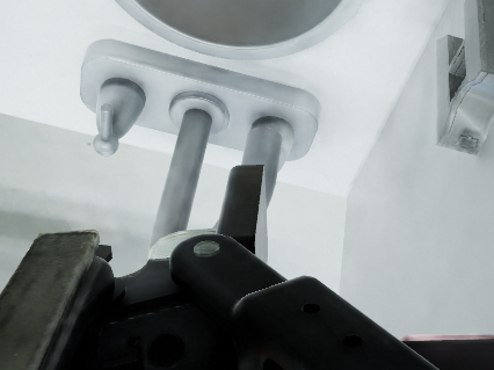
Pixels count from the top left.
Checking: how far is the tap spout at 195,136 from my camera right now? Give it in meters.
The depth is 0.471 meters.
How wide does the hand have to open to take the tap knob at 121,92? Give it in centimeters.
I'd estimate 2.5 centimeters.
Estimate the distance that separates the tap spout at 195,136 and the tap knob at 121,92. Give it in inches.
Roughly 2.1 inches in a straight line.
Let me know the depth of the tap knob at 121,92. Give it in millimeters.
Close to 471 millimeters.
